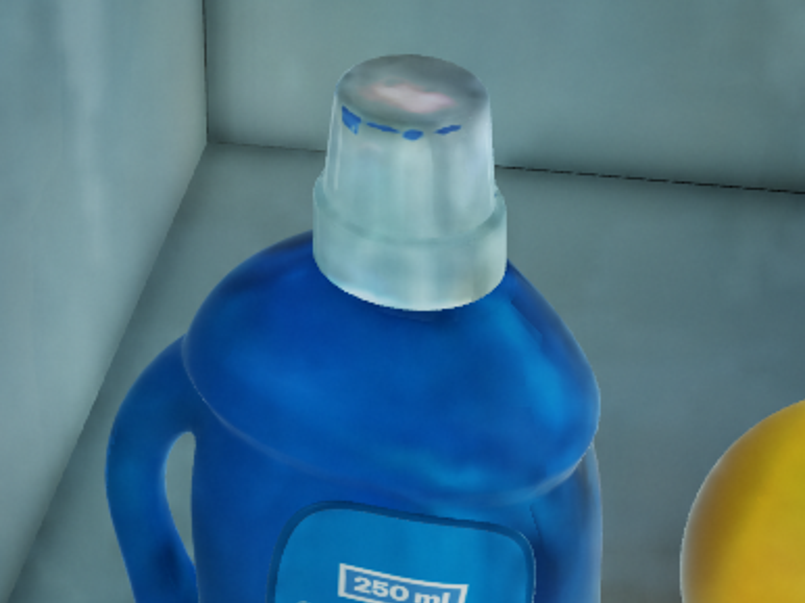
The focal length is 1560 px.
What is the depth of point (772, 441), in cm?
25.3
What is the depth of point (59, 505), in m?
0.318
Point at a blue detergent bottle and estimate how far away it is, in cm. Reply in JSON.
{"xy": [453, 462], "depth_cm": 19.7}
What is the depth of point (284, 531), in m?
0.208
